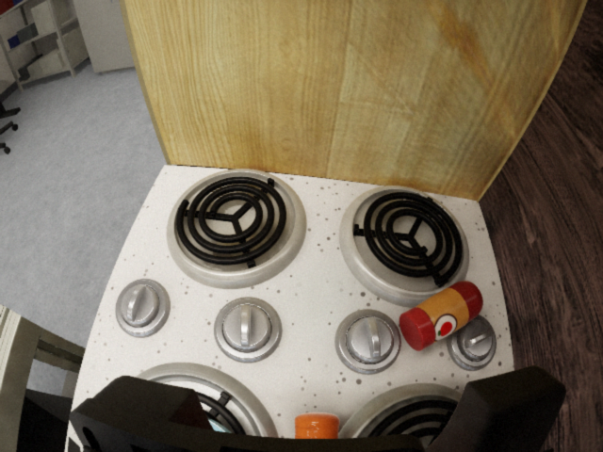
the sauce bottle at pixel column 468, row 300 z-depth (centimeters): 19.6
depth to the dial at pixel column 139, row 309 (centimeters): 20.6
the dial at pixel column 139, row 309 to the sauce bottle at pixel column 468, row 300 straight line (centimeters): 26.7
pixel column 309, row 38 distance to camera (centimeters): 19.1
